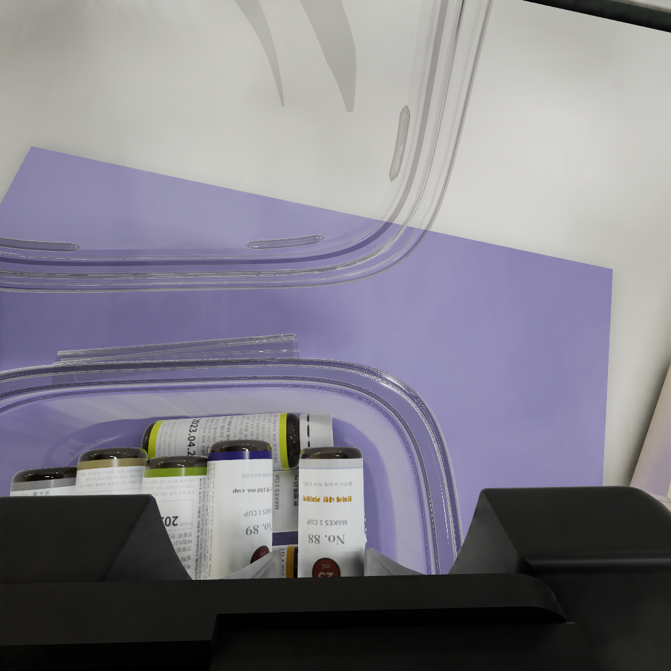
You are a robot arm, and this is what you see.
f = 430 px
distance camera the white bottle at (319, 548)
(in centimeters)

14.3 cm

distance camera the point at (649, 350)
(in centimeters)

21.5 cm

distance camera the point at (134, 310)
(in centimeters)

21.6 cm

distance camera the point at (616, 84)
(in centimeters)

26.3 cm

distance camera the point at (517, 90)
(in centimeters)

26.1 cm

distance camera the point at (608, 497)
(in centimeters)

4.7 cm

